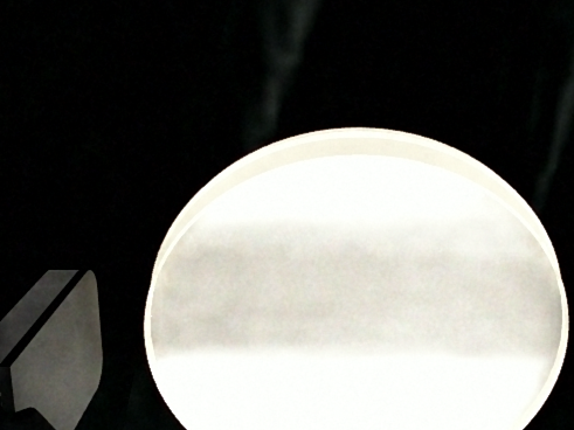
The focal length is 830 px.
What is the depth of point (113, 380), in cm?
17.1
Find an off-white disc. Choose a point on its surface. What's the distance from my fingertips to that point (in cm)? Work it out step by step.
Where the fingertips would meet: at (342, 307), depth: about 15.2 cm
Off-white disc: at (272, 312), depth: about 15.0 cm
Ahead = object depth - fingertip depth = 15.0 - 15.2 = -0.2 cm
Right of the fingertips: about -1.2 cm
Down from the fingertips: about 0.1 cm
Distance = sqrt(ahead^2 + right^2 + down^2) = sqrt((-0.2)^2 + (-1.2)^2 + 0.1^2) = 1.2 cm
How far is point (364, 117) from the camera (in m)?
0.145
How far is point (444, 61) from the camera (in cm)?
14.1
